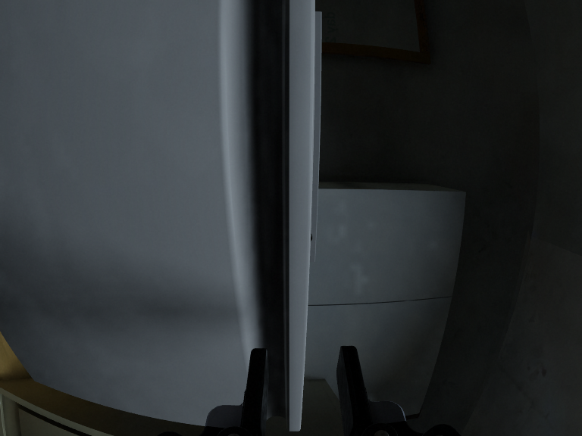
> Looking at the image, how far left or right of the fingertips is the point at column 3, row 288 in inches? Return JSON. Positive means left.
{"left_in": 9}
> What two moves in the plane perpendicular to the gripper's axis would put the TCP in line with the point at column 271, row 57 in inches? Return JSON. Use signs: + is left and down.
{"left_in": 1, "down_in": -5}
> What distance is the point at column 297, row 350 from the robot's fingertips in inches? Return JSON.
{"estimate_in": 2}
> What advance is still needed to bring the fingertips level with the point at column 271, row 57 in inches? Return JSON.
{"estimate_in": 2}
